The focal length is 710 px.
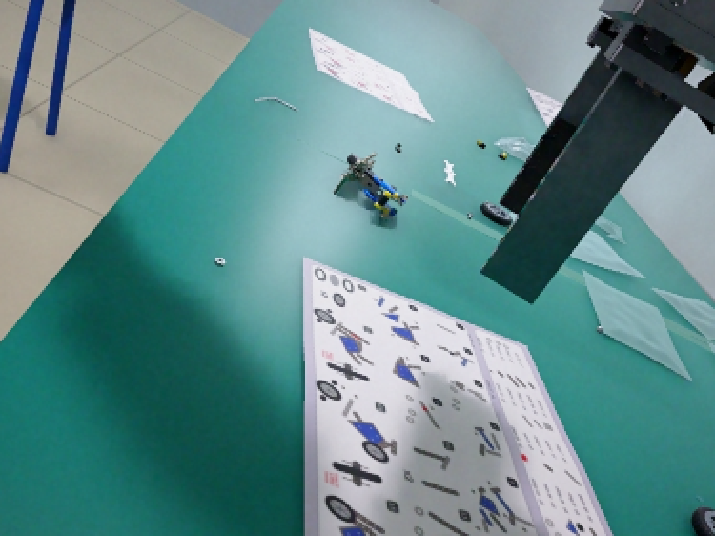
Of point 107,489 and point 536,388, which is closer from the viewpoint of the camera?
point 107,489

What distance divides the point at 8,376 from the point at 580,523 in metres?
0.266

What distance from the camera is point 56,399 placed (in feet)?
0.854

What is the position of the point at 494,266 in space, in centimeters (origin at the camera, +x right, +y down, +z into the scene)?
(5.2, -0.1, 26.9)

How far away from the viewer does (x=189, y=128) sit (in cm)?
52.7

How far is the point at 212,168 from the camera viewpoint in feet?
1.602

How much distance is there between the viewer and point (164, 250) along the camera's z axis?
0.375 meters

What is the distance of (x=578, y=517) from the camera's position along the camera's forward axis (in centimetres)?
35.1

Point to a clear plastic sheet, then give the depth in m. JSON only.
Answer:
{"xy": [597, 252], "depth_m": 0.775}

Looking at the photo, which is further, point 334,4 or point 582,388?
point 334,4

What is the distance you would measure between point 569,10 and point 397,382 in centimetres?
171.3

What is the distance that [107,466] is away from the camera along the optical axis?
9.73 inches

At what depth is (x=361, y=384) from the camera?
354mm

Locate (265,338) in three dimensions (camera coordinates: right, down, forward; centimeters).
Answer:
(-4.5, 3.5, 35.4)

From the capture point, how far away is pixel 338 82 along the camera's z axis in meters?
0.871

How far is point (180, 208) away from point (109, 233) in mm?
63

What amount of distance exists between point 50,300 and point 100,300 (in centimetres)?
2.2

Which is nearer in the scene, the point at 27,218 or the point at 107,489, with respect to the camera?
the point at 107,489
